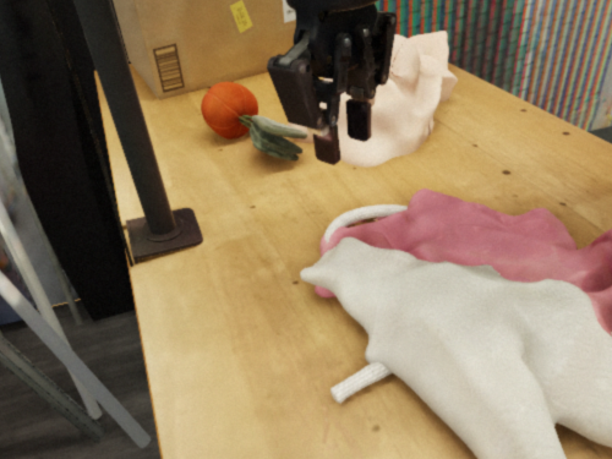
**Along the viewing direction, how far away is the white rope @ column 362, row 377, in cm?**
38.3 cm

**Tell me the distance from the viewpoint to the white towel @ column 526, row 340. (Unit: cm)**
35.3 cm

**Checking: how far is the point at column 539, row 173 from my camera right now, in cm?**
60.1 cm

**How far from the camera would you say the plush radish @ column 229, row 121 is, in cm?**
68.7 cm

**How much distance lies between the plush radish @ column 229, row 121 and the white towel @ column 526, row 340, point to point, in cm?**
47.7 cm

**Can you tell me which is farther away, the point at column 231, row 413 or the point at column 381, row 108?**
The point at column 381, row 108

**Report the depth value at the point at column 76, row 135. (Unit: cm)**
124.4 cm

